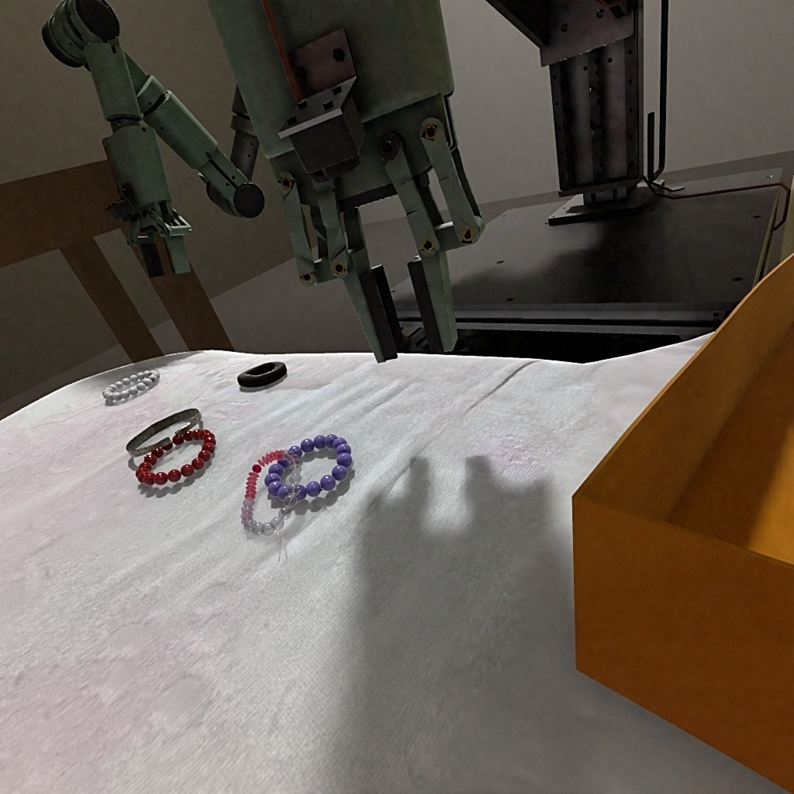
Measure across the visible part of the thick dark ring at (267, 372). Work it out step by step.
Actual span ≈ 4.8 cm
Edges: (239, 384), (285, 365)
Apparent span = √((285 − 239)² + (384 − 365)²) = 50 px
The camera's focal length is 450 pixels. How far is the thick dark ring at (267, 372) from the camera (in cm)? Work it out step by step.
Distance from the camera = focal length × actual span / apparent span = 450 × 4.8 / 50 = 43.2 cm
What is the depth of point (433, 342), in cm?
24.2
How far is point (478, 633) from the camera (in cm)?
17.0
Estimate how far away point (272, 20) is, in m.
0.18
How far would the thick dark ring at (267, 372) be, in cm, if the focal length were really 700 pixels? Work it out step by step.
Distance from the camera = focal length × actual span / apparent span = 700 × 4.8 / 50 = 67.2 cm
